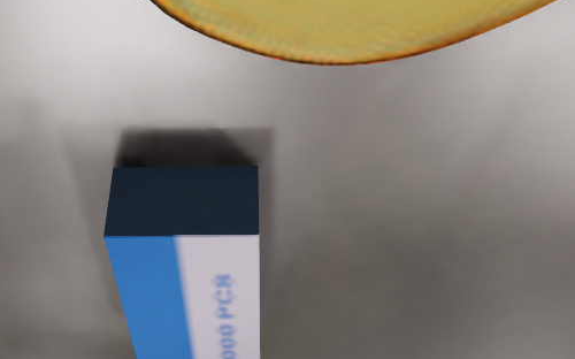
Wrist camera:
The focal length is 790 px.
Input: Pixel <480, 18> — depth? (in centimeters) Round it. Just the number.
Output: 13
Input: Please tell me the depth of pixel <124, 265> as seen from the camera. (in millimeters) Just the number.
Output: 195
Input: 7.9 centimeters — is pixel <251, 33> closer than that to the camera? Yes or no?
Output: no
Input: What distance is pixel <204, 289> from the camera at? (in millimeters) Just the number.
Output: 205
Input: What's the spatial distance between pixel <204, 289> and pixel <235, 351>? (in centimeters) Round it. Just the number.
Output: 4
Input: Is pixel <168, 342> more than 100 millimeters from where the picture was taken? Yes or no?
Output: yes
